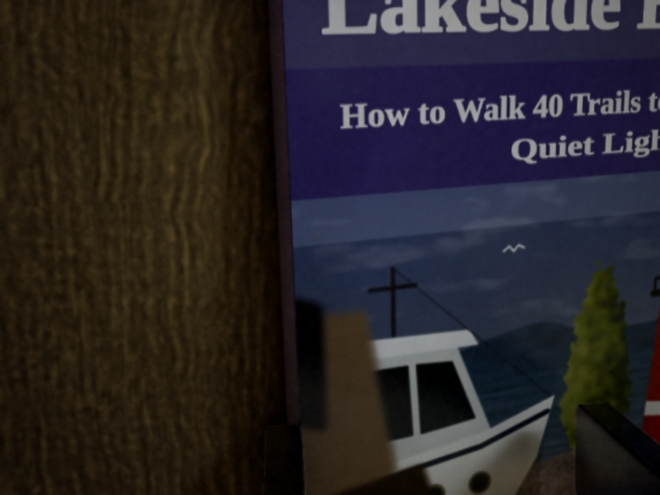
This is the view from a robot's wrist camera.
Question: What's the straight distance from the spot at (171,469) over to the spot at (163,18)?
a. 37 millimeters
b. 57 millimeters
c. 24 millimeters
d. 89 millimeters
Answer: d

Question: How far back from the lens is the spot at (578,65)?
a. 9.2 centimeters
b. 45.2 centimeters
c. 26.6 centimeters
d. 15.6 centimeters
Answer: d

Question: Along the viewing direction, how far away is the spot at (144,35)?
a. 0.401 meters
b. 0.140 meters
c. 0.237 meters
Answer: b

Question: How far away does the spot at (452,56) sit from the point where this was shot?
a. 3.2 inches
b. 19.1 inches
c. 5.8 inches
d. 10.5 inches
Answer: c

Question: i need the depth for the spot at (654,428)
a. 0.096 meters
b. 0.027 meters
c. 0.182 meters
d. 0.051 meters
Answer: c

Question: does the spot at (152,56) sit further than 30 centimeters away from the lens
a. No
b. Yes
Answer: a

